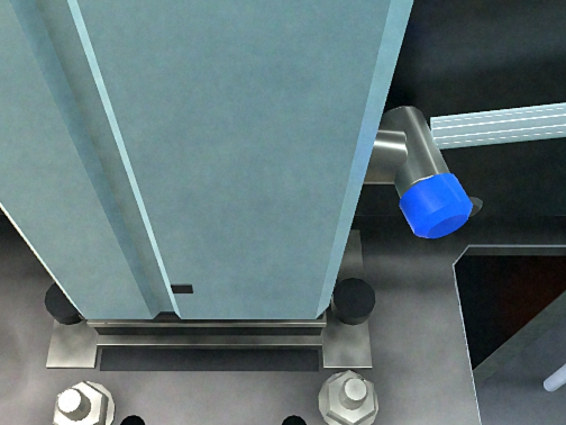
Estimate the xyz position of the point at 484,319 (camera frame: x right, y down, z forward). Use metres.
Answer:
(0.082, 0.044, 0.250)

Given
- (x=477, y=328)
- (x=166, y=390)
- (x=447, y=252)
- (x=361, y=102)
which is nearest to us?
(x=361, y=102)

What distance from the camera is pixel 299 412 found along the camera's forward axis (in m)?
0.14

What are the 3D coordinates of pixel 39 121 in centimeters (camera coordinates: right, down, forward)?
(-2.8, -1.0, 6.8)

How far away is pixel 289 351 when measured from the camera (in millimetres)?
152

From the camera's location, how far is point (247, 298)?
116 millimetres

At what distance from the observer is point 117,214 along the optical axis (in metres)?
0.09

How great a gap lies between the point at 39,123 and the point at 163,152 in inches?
0.57

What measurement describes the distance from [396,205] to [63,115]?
9.2cm

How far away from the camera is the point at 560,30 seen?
95 millimetres

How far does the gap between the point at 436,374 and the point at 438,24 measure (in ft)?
0.30

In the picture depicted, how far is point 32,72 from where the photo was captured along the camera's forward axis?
61mm

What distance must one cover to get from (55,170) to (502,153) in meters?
0.09

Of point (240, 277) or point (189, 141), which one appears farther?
point (240, 277)

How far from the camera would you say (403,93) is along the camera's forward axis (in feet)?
0.35

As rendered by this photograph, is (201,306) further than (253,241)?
Yes

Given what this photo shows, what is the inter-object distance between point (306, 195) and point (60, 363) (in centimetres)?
9.5

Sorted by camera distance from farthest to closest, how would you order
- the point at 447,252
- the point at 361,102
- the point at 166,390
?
the point at 447,252
the point at 166,390
the point at 361,102

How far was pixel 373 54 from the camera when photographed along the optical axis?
60 millimetres

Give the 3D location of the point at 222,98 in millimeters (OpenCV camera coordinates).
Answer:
(-7, -12, 65)

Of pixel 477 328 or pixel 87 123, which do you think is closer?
pixel 87 123

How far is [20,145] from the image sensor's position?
0.235 feet
